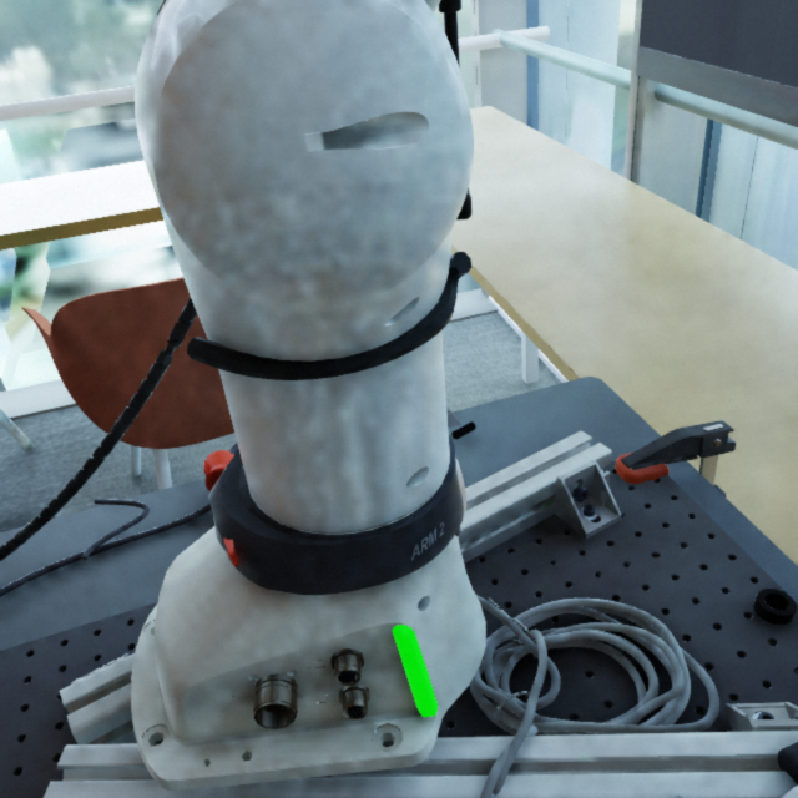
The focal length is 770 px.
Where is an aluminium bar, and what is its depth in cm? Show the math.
Location: (515, 491)
Edges: (514, 464), (544, 519)
Span in pixels = √((544 - 514)² + (519 - 464)²) = 63 px
Real span ≈ 5.3 cm
Depth = focal length × real span / span in pixels = 770 × 5.3 / 63 = 64.8 cm
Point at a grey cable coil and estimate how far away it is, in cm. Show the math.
Location: (506, 720)
Edges: (473, 697), (708, 675)
Span in pixels = √((708 - 473)² + (697 - 675)²) = 236 px
Real span ≈ 15.3 cm
Depth = focal length × real span / span in pixels = 770 × 15.3 / 236 = 49.9 cm
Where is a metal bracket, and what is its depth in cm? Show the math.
Location: (589, 493)
Edges: (568, 472), (597, 532)
Span in pixels = √((597 - 568)² + (532 - 472)²) = 67 px
Real span ≈ 5.3 cm
Depth = focal length × real span / span in pixels = 770 × 5.3 / 67 = 60.9 cm
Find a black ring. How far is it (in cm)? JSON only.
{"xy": [788, 615], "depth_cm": 53.3}
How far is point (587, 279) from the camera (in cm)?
127.5
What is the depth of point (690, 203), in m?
1.775
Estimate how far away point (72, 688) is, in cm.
50.3
